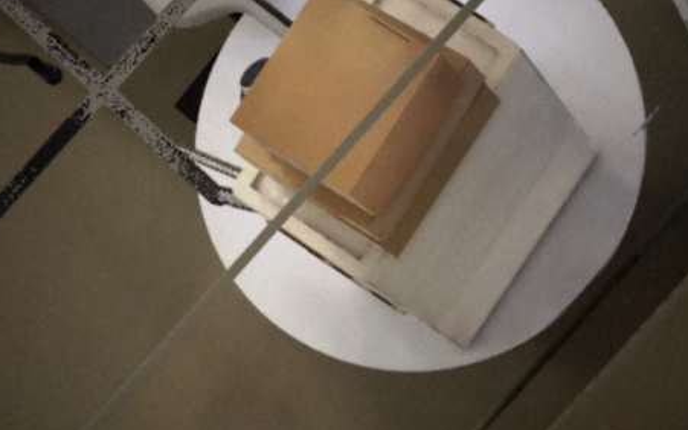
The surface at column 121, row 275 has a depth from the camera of 6.14 metres.
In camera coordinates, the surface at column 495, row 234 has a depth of 4.87 metres.
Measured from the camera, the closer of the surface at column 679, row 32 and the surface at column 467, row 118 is the surface at column 467, row 118.
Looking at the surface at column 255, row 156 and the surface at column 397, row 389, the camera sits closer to the surface at column 255, row 156.
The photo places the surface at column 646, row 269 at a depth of 5.84 metres.
